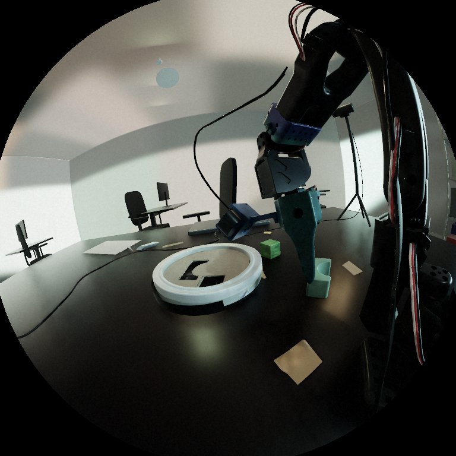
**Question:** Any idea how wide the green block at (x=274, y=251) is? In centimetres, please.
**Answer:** 3.9 centimeters

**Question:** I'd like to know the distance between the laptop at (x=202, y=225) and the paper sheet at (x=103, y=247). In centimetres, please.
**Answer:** 43.8 centimeters

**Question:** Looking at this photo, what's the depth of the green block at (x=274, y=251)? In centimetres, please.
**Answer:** 30.4 centimeters

